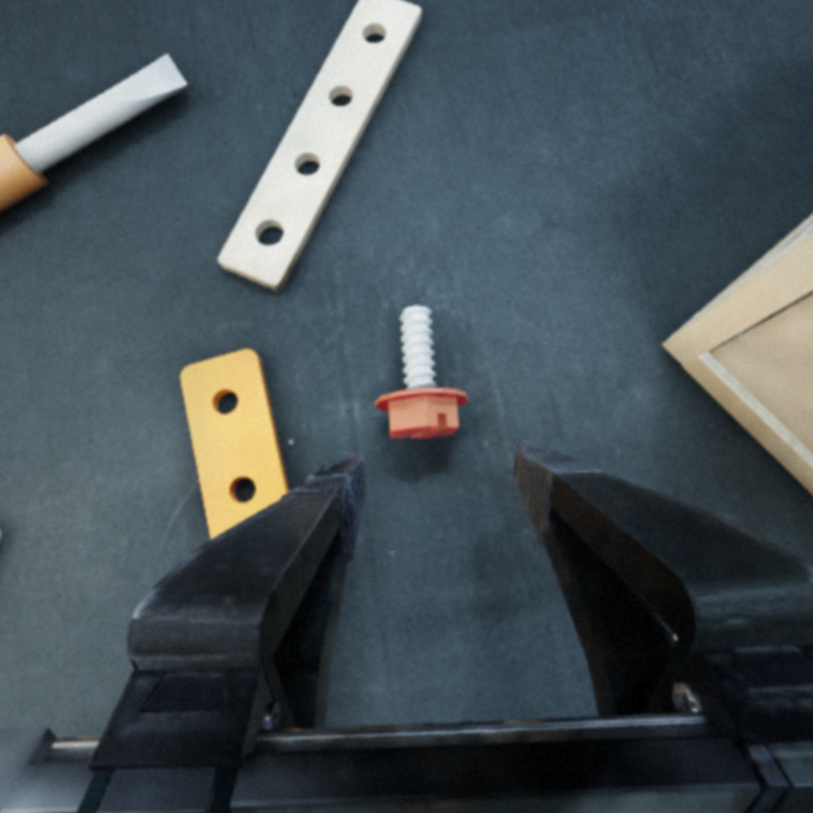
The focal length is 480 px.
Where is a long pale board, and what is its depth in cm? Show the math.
Pixel: (325, 127)
Edges: (292, 122), (351, 153)
Span in pixels = sqrt((351 - 292)^2 + (153 - 122)^2) = 67 px
Actual span ≈ 3.0 cm
Distance from the camera = focal length * actual span / span in pixels = 480 * 3.0 / 67 = 21.5 cm
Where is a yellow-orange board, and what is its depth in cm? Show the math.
Pixel: (233, 440)
Edges: (193, 451), (276, 433)
Span in pixels = sqrt((276 - 193)^2 + (451 - 433)^2) = 85 px
Actual span ≈ 3.3 cm
Distance from the camera = focal length * actual span / span in pixels = 480 * 3.3 / 85 = 18.6 cm
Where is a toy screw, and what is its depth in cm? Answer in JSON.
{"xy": [429, 417], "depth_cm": 16.1}
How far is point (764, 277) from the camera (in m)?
0.14
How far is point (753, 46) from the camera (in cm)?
21.9
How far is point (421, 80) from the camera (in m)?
0.22
